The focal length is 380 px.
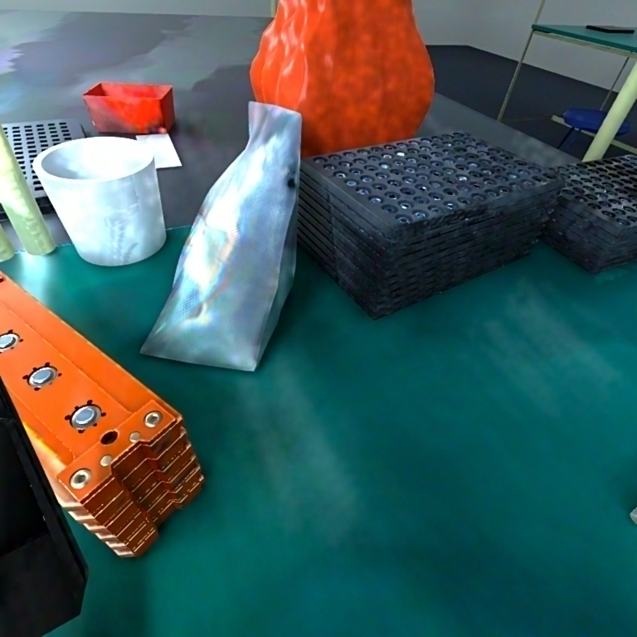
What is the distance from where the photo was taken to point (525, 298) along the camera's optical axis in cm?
43.6

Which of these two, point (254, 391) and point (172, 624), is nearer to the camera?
point (172, 624)

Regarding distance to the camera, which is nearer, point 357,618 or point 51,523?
point 51,523

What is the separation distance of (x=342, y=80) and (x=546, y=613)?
59.1 cm

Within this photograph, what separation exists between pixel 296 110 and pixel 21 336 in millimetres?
454

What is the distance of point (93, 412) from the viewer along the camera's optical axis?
19.4 cm

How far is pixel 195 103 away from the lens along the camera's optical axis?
0.849 metres

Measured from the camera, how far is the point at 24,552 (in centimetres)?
7.9

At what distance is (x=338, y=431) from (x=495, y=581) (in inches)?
5.25

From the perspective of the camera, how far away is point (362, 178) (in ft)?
1.308

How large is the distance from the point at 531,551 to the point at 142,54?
145.0 cm

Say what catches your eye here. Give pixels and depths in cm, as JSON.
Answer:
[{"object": "silvery bag", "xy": [235, 235], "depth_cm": 36.0}, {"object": "small red bin", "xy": [123, 109], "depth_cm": 66.4}, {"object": "white cylinder", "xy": [110, 232], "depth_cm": 39.3}]

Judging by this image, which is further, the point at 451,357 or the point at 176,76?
the point at 176,76

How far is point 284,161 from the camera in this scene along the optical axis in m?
0.355

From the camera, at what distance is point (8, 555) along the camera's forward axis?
0.079 meters

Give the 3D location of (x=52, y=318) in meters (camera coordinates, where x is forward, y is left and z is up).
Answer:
(0.241, 0.167, 0.000)

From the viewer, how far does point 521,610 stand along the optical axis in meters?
0.224

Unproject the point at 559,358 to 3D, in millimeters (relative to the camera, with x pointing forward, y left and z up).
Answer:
(372, -233, -39)
